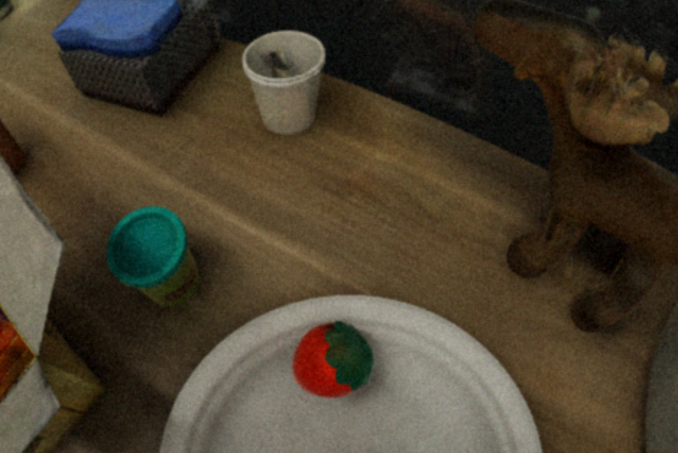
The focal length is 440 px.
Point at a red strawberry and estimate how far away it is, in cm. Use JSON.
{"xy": [334, 369], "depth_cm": 21.6}
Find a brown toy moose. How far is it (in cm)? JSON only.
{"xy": [602, 175], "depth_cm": 20.4}
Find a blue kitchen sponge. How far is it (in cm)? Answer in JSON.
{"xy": [136, 31], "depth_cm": 28.7}
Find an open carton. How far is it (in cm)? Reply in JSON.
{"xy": [29, 410], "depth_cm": 15.2}
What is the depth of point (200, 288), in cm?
28.0
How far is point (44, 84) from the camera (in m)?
0.379
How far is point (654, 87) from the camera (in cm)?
19.1
